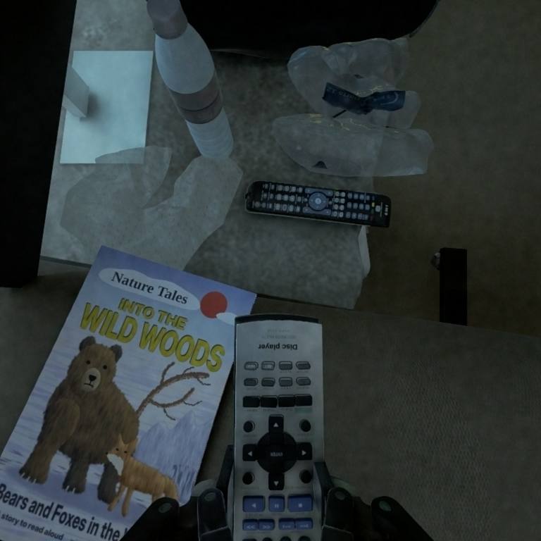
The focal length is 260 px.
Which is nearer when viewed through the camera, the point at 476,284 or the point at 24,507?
the point at 24,507

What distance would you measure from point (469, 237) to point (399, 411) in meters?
1.00

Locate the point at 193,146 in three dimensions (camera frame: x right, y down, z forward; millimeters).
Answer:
(-121, -194, 402)

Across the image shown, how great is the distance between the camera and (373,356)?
240mm

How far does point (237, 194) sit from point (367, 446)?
345 mm

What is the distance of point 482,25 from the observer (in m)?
1.05

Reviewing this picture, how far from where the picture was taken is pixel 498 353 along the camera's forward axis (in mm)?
256

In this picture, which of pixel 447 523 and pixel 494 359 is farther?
pixel 494 359

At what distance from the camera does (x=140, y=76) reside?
1.356 feet

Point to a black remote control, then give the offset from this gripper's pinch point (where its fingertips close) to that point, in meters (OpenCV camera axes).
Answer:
[284, 204], offset (0.017, -0.214, 0.196)

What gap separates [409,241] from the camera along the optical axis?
37.85 inches

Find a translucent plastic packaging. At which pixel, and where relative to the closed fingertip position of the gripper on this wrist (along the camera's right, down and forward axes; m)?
[339,100], offset (0.093, -0.357, 0.190)

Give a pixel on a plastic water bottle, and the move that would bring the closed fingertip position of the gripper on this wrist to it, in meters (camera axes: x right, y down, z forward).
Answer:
[197, 95], offset (-0.078, -0.303, 0.100)

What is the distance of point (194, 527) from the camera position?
0.11 meters

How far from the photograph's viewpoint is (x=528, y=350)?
0.27 meters

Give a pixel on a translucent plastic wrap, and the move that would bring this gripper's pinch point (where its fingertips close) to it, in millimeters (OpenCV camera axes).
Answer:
(183, 222), offset (-131, -193, 214)

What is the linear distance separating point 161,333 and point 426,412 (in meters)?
0.24

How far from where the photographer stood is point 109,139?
40.3 centimetres

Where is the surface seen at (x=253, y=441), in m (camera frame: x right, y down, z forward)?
(-0.010, 0.098, 0.147)

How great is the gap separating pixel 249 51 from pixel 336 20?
0.13 m

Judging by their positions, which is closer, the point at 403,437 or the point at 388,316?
the point at 403,437

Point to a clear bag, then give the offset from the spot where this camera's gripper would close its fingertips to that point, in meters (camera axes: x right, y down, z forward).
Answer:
(384, 67), offset (0.157, -0.405, 0.193)
